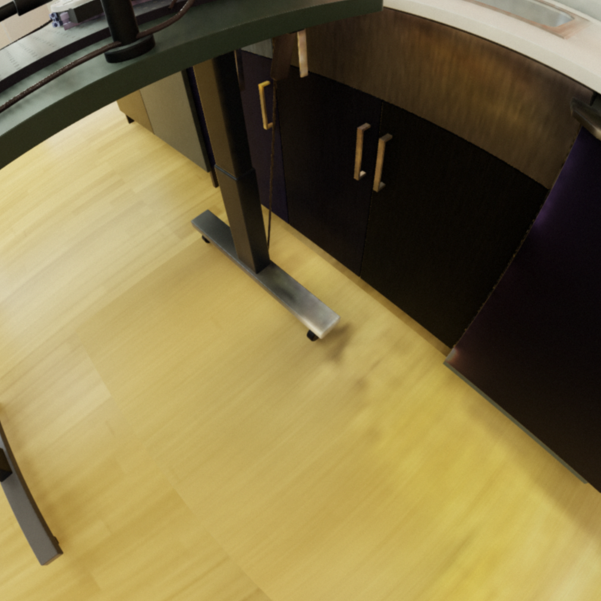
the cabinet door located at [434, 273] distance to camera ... 81.2 cm
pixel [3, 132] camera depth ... 20.1 cm
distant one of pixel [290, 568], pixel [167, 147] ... pixel [167, 147]
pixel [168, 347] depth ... 108.8 cm
